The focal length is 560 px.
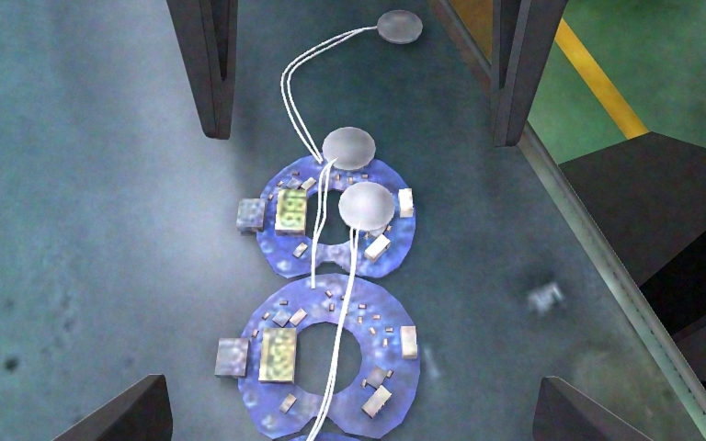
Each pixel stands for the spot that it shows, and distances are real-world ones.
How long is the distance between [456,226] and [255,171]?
66 mm

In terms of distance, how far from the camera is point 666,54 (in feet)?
4.08

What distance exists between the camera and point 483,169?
181 millimetres

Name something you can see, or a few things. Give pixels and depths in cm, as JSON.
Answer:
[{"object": "blue circuit board", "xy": [264, 383], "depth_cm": 14.6}]

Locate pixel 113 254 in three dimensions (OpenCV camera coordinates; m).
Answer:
(-0.071, 0.010, 0.166)

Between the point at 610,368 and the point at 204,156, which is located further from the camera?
the point at 204,156

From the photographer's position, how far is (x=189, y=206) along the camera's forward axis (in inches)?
6.86

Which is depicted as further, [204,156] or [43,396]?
[204,156]

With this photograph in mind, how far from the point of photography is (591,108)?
3.832 feet

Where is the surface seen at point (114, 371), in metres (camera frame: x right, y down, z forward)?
(-0.064, 0.040, 0.149)

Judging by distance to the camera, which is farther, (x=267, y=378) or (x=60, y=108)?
(x=60, y=108)

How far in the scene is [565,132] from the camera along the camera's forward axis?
1.14 metres

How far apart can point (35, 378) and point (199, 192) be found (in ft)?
0.22

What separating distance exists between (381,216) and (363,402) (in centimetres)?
5.3

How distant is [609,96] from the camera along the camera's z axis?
46.58 inches

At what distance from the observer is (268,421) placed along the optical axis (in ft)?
0.47

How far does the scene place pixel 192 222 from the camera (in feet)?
0.56

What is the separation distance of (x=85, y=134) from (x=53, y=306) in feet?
0.20
